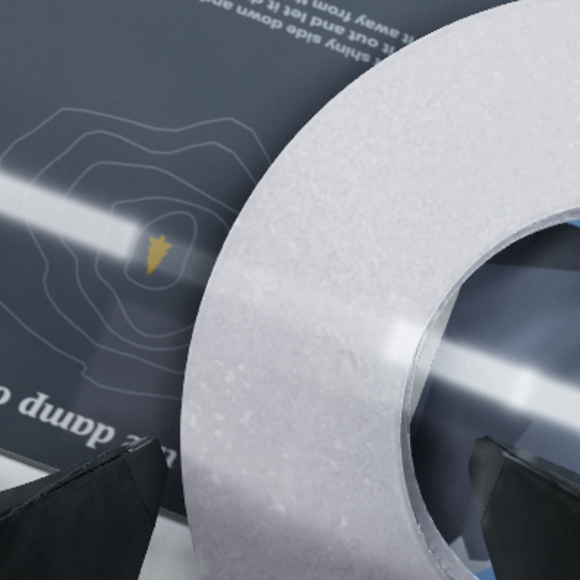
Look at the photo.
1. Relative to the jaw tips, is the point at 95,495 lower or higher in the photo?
In the photo, the point at 95,495 appears lower than the jaw tips.
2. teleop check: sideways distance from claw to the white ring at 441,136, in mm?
It comes to 28mm to the right.
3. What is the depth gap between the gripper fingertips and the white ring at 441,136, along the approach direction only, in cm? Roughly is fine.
Around 4cm to go.
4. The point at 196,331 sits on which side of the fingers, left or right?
That's left.
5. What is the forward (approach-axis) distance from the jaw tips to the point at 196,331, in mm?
Estimated 15mm.
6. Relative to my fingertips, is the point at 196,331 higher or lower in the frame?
The point at 196,331 is higher in the frame.
